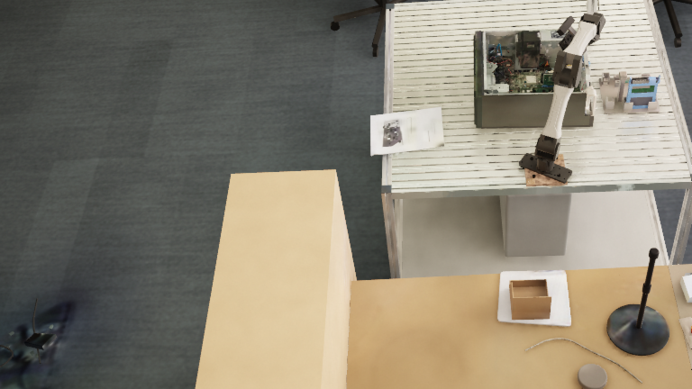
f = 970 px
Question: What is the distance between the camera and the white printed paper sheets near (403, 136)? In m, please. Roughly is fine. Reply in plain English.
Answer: The depth of the white printed paper sheets near (403, 136) is 3.9 m.

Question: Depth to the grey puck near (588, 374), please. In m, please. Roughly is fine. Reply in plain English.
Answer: The distance between the camera and the grey puck near (588, 374) comes out to 3.2 m.

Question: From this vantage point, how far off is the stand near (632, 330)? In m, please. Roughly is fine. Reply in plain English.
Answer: The stand near (632, 330) is at a depth of 3.3 m.

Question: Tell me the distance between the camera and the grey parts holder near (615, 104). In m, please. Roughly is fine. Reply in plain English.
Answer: From the viewpoint of this photo, the grey parts holder near (615, 104) is 3.9 m away.

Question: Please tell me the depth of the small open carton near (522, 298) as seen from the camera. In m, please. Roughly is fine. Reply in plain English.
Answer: From the viewpoint of this photo, the small open carton near (522, 298) is 3.3 m away.

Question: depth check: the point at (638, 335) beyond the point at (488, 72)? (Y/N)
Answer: N.

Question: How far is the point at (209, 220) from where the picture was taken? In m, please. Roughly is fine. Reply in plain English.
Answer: The point at (209, 220) sits 4.9 m from the camera.

